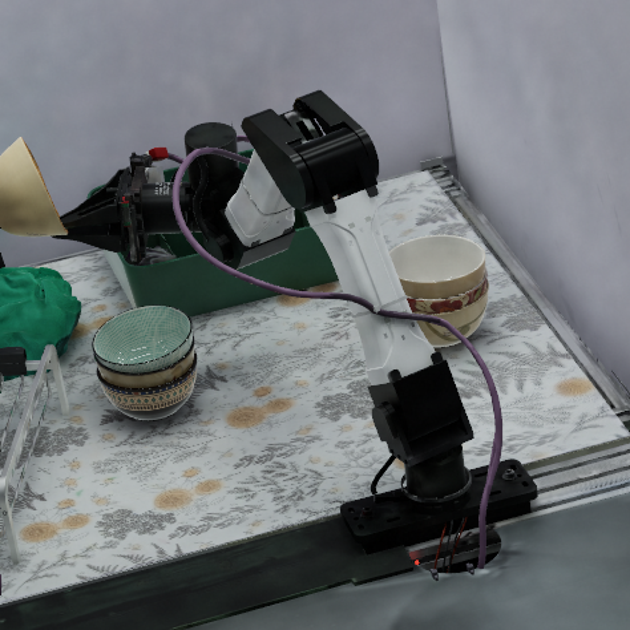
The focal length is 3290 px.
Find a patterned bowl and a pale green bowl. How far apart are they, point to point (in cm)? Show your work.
Patterned bowl: at (124, 400), depth ≈ 363.6 cm
Pale green bowl: at (122, 339), depth ≈ 369.6 cm
Difference in the image plane ≈ 6.7 cm
Depth difference = 369.6 - 363.6 = 6.0 cm
Straight-line distance = sqrt(difference in the image plane^2 + depth difference^2) = sqrt(6.7^2 + 6.0^2) = 9.0 cm
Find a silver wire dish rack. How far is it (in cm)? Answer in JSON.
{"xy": [16, 358], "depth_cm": 367.1}
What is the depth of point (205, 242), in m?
3.625
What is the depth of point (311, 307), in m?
3.867
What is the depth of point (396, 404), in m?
3.370
